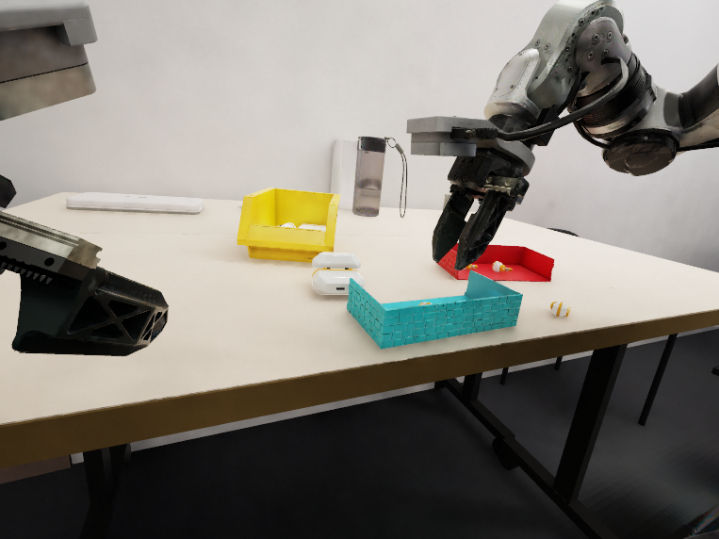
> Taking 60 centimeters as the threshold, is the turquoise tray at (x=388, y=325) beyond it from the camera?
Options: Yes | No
No
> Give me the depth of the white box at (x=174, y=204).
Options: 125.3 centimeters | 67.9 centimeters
67.9 centimeters
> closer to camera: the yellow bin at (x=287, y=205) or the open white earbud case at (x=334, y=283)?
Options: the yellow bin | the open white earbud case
the open white earbud case
